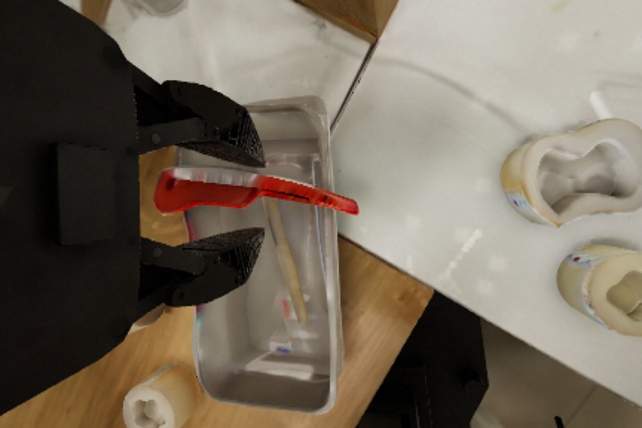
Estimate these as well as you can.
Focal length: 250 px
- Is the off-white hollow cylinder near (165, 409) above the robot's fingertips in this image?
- no
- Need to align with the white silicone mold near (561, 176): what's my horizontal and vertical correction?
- right 23.7 cm, up 1.8 cm
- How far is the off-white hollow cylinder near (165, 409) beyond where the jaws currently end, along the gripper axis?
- 4.1 cm
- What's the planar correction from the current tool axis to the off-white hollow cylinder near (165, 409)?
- left 13.1 cm, down 22.2 cm
